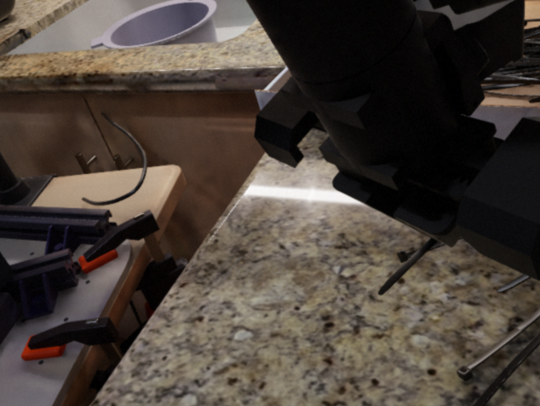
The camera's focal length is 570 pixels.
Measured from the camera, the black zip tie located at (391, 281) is 0.315 m away.
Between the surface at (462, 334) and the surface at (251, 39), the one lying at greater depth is the surface at (251, 39).
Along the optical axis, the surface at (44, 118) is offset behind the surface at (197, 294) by 0.583 m.
